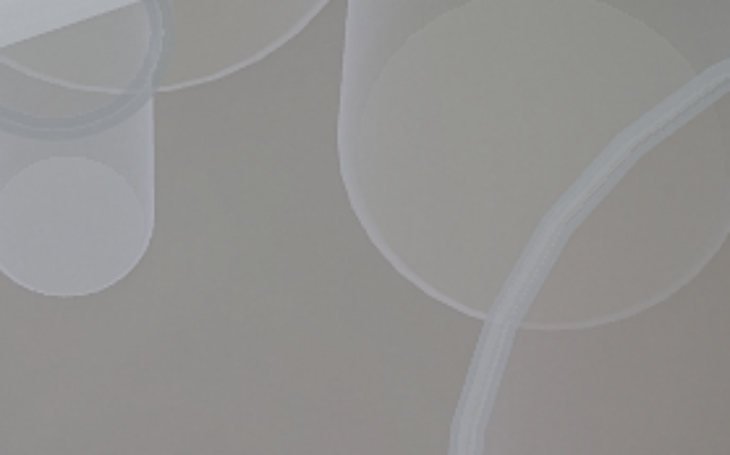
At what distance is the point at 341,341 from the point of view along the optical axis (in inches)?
14.53

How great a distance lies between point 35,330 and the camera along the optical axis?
36.8cm

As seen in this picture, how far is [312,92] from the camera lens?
379mm

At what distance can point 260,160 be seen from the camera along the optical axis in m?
0.376

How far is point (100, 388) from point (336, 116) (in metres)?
0.035

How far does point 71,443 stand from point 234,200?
28mm

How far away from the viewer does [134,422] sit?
36.5 centimetres

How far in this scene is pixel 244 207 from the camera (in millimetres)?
374

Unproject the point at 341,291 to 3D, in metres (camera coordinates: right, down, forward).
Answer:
(-0.002, 0.006, 0.371)

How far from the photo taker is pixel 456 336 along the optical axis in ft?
1.213

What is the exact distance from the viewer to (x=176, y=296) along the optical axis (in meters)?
0.370

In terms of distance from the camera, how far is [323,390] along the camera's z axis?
0.367 meters

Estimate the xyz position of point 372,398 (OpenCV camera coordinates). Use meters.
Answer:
(0.001, 0.015, 0.367)

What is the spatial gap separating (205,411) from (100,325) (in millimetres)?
13

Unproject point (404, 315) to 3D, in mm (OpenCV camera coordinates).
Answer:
(4, 8, 370)

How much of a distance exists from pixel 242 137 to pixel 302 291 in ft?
0.054
